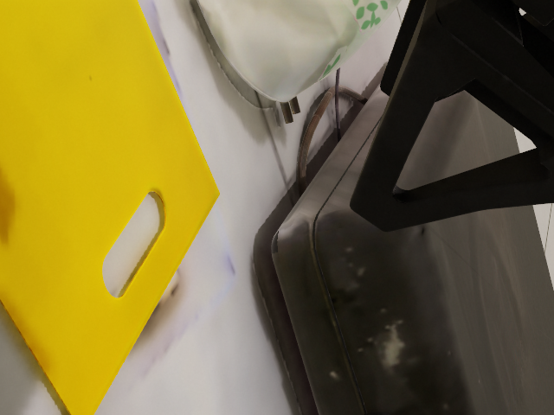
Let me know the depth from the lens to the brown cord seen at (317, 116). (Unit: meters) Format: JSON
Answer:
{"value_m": 0.782}
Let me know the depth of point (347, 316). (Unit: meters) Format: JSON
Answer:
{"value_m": 0.656}
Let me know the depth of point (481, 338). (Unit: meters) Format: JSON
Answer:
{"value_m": 0.723}
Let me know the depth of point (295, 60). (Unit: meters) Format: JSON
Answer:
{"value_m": 0.666}
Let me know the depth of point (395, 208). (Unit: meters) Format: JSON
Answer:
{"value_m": 0.303}
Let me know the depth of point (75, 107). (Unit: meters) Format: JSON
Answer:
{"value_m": 0.502}
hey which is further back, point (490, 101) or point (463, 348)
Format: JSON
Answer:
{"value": "point (463, 348)"}
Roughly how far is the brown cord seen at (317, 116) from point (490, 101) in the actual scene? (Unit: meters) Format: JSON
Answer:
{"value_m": 0.521}
